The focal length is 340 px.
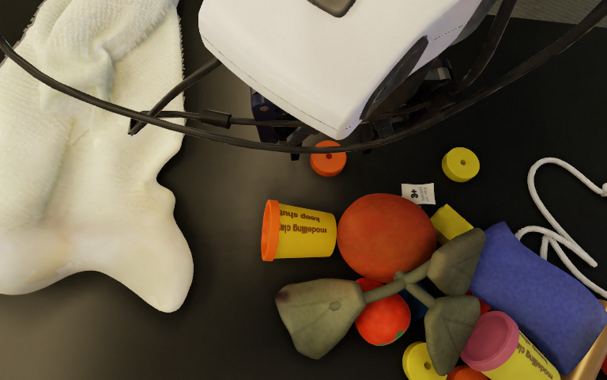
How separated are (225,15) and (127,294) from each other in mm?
251

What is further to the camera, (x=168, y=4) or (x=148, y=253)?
(x=168, y=4)

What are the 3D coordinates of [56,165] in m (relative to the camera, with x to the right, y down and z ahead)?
(-0.211, -0.021, 0.290)

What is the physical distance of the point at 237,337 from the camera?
10.82 inches

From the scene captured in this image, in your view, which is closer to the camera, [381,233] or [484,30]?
[381,233]

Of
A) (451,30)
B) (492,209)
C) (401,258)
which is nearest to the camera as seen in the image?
(451,30)

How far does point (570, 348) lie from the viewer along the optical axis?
275mm

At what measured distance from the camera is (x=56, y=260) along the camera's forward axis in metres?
0.246

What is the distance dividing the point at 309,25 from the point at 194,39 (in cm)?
31.0

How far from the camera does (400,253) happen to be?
242 mm

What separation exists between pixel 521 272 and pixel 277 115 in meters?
0.245

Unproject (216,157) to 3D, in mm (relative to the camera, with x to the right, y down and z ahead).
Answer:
(-84, -31, 325)

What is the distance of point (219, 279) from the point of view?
0.289m

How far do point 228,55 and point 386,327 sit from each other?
0.704 ft

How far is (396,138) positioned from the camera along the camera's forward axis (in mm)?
213

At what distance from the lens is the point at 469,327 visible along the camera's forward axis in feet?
0.880

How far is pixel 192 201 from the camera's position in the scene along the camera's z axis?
30.9 cm

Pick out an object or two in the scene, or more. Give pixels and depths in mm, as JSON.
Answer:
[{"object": "white cord", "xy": [551, 237], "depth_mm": 321}, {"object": "yellow tub", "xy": [316, 242], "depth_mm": 269}, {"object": "yellow disc", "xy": [465, 160], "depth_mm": 335}]
